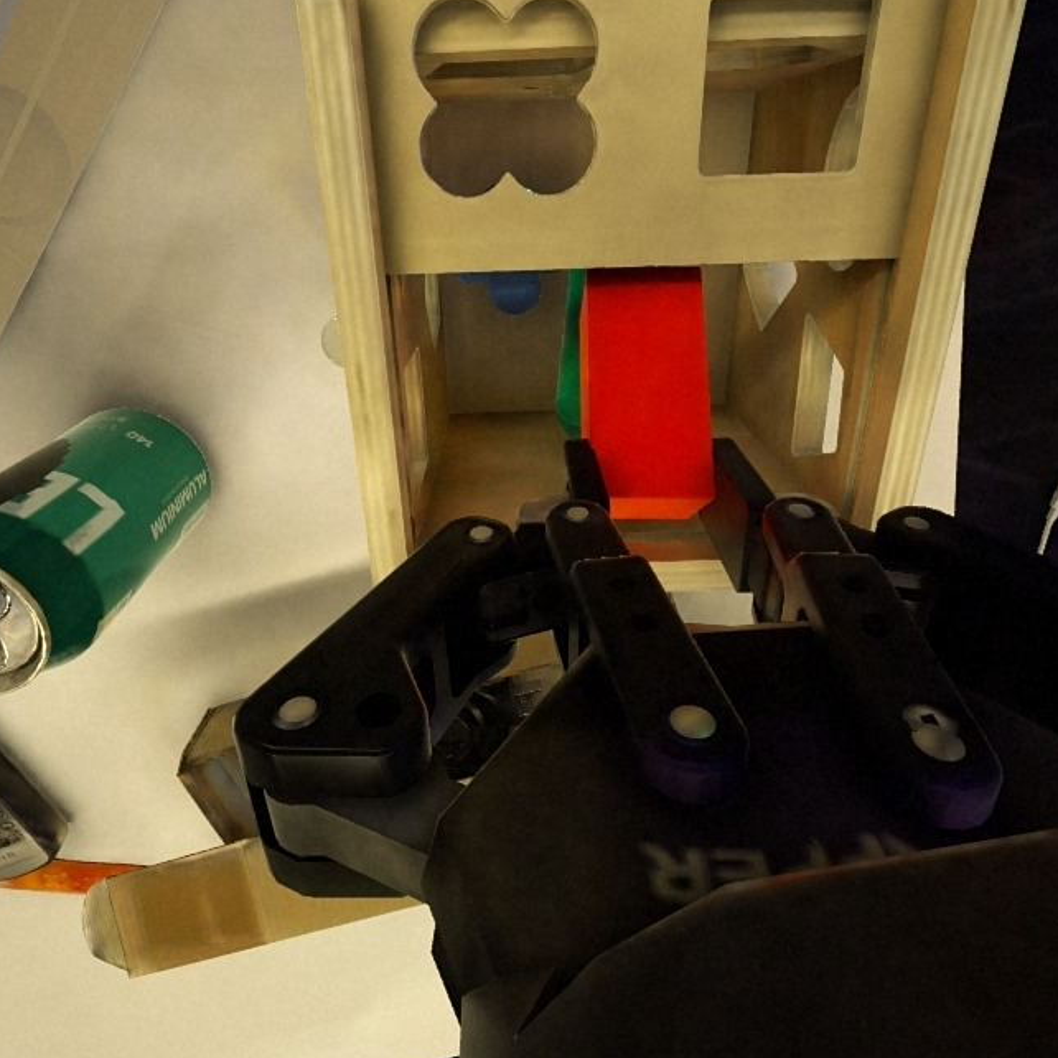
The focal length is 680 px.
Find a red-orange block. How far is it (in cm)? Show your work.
Pixel: (664, 350)
Edge pixels: (582, 396), (708, 389)
Apparent size = √((708 − 582)² + (396 − 389)²) = 126 px
Real size ≈ 3.1 cm
Depth = focal length × real size / apparent size = 680 × 3.1 / 126 = 16.7 cm
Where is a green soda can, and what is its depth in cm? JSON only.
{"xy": [102, 524], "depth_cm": 23.6}
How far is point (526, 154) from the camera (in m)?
0.26
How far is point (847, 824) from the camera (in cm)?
7.0
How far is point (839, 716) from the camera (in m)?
0.08
